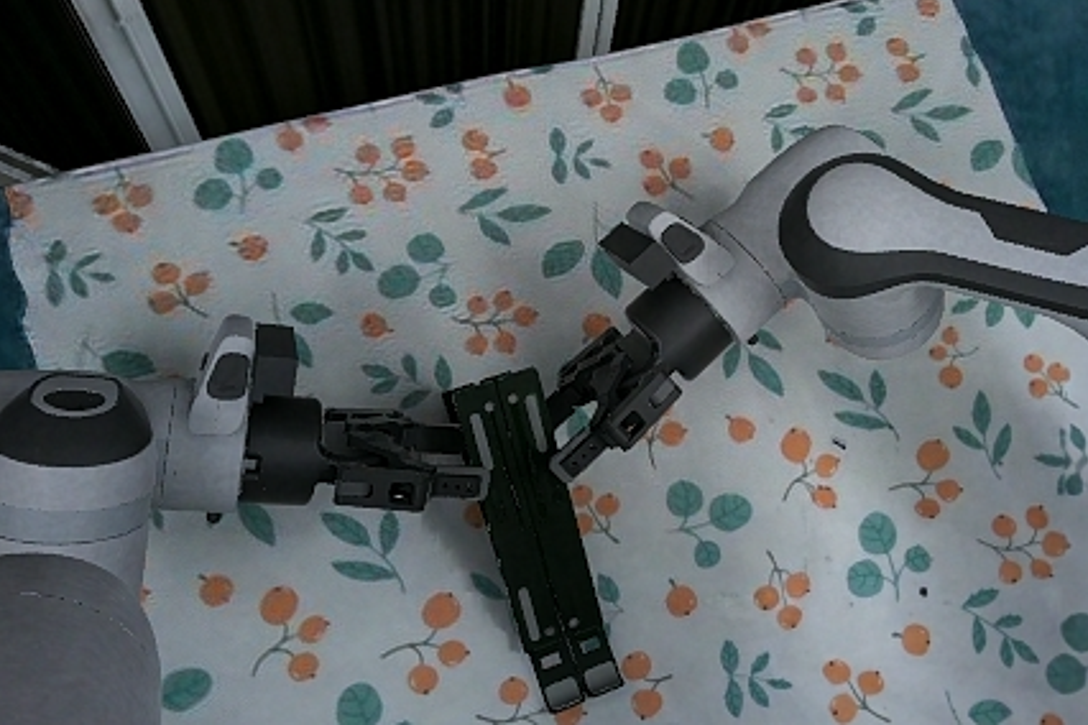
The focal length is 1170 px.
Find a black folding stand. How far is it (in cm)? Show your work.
Pixel: (514, 440)
Edge pixels: (495, 554), (579, 526)
Span in pixels = √((579 − 495)² + (554 − 526)²) = 89 px
Physical span ≈ 6.5 cm
Distance from the camera = focal length × physical span ÷ span in pixels = 1170 × 6.5 ÷ 89 = 85.4 cm
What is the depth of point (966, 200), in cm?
74.0
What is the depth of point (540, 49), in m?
1.665
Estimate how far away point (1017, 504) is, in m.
1.017
